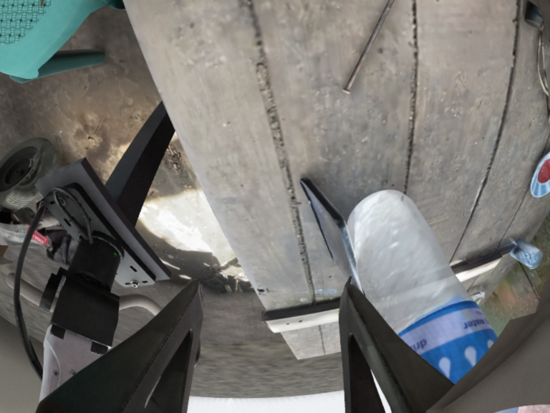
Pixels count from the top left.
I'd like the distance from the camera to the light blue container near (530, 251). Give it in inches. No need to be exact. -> 15 inches
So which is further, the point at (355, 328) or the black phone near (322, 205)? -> the black phone near (322, 205)
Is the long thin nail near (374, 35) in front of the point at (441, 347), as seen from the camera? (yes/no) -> no
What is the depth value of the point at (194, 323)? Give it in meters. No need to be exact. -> 0.09 meters
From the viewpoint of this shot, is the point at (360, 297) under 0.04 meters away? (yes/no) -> no
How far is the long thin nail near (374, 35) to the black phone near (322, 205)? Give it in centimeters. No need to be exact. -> 15 centimeters
